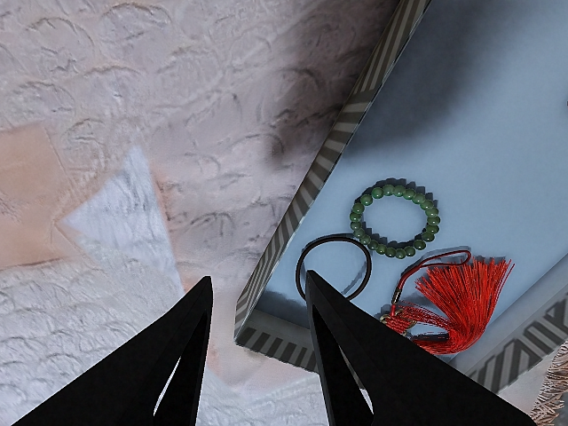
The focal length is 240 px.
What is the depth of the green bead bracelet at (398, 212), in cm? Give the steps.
Real span ≈ 5.1 cm
Edges: (378, 253), (410, 189)
Span in the image = √((410 - 378)² + (253 - 189)²) = 72 px
Depth = focal length × real span / span in the image = 240 × 5.1 / 72 = 17.0 cm
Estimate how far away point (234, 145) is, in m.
0.162
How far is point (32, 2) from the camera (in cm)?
13.2
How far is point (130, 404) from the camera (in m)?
0.046
